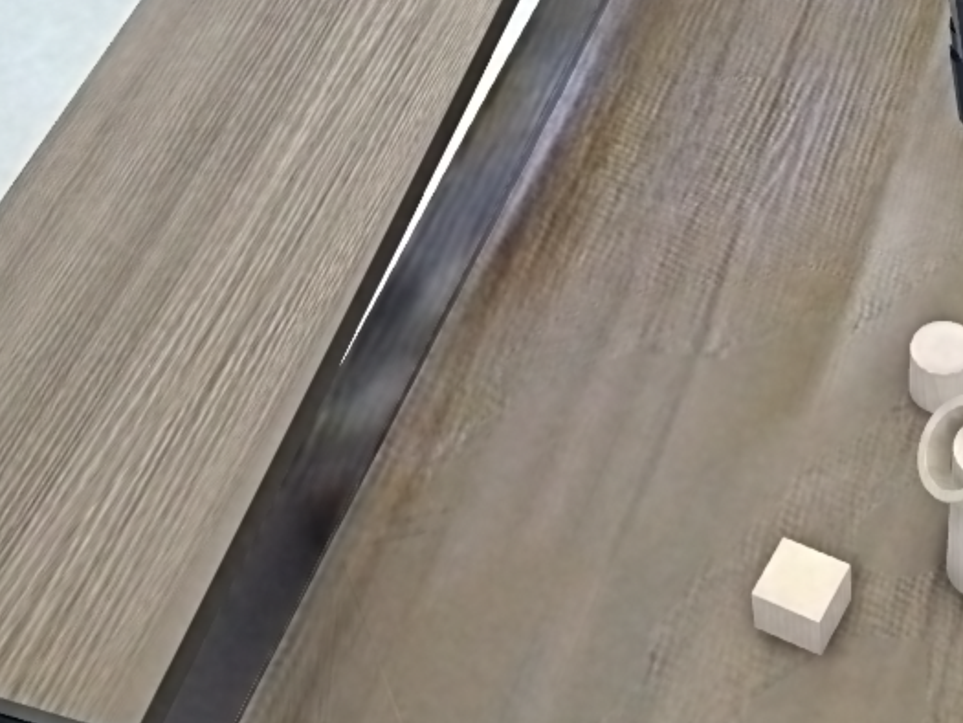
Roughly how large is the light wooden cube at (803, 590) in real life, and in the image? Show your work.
Physical size: about 3.9 cm
Endpoints: (783, 638), (820, 552)
Size in the image = sqrt((820 - 783)^2 + (638 - 552)^2) = 94 px
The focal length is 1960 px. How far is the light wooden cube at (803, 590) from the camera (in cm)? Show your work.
Depth = focal length * physical size / size in the image = 1960 * 3.9 / 94 = 81.3 cm
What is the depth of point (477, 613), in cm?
81.3
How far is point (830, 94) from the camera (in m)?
0.974
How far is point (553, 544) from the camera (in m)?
0.830
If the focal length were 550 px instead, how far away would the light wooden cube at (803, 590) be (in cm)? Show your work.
Depth = focal length * physical size / size in the image = 550 * 3.9 / 94 = 22.8 cm
